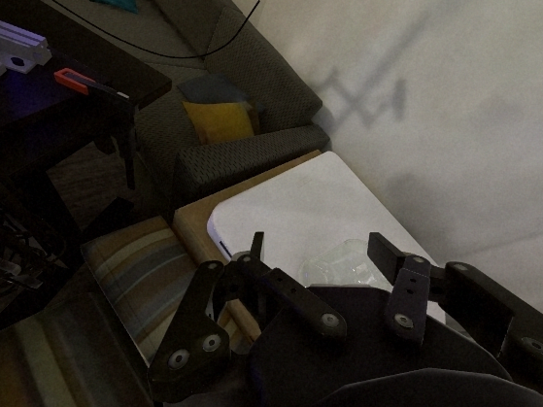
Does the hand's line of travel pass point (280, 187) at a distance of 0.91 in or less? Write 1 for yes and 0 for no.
0

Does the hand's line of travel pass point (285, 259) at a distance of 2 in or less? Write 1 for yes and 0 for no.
0

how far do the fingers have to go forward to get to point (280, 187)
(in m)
0.319 m

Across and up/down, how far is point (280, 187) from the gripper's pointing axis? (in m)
Left 0.027 m, then down 0.027 m

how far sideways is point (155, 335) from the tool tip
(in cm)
Left 20.5 cm

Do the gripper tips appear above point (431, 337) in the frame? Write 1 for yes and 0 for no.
1

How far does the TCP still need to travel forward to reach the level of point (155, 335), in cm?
5.2 cm

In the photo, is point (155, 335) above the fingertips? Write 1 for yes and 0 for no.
0

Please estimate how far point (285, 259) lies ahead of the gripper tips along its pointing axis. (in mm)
178 mm

